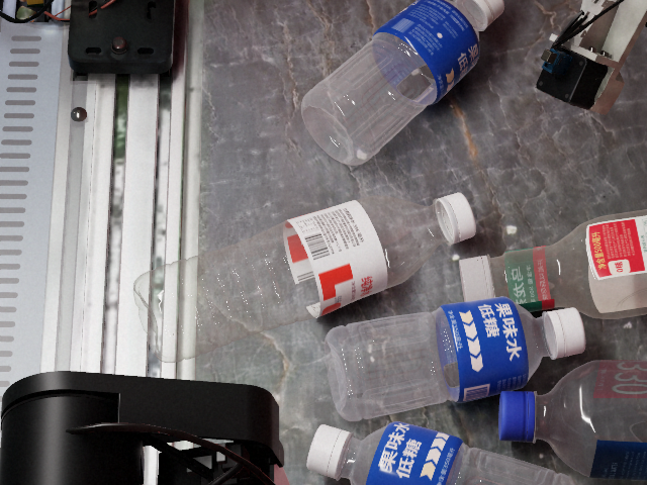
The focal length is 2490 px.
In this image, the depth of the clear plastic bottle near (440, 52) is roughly 166 centimeters.
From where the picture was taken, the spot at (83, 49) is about 170 centimeters away.
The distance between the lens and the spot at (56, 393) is 111 centimeters.
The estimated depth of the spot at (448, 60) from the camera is 166 centimeters.
